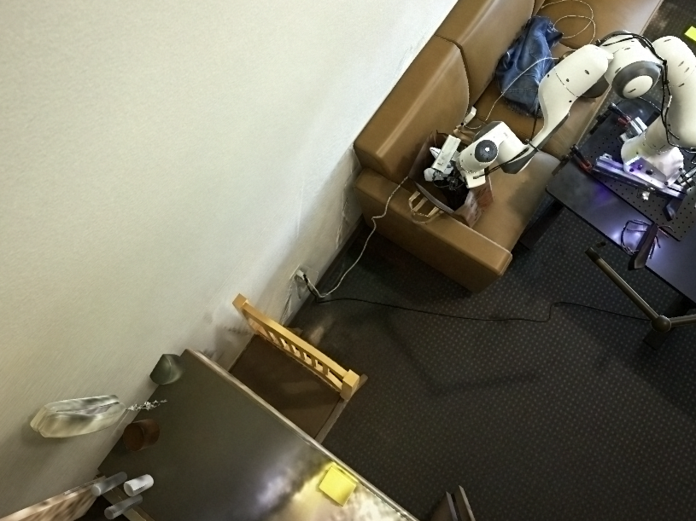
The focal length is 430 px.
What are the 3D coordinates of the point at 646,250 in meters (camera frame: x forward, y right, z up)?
(1.484, 1.075, 0.037)

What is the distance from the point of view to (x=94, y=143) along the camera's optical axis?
29.04 inches

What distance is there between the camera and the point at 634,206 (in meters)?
1.555

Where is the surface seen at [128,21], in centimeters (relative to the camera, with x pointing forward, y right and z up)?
(65.7, -32.7, 35.9)

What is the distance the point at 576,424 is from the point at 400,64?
6.215ft

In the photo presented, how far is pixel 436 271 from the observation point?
236.7 cm

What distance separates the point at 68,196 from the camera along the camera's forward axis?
76.0 cm

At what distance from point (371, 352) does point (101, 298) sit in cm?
155.7

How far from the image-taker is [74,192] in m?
0.764

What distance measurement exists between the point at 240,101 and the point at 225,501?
1136 millimetres

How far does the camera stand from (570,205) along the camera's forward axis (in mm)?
1604

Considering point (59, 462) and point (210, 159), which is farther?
point (59, 462)

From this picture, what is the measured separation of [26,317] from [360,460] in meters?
1.785

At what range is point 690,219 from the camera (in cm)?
151.7

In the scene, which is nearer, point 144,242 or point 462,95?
point 144,242

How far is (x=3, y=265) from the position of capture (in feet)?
2.427

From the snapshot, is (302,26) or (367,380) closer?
(302,26)
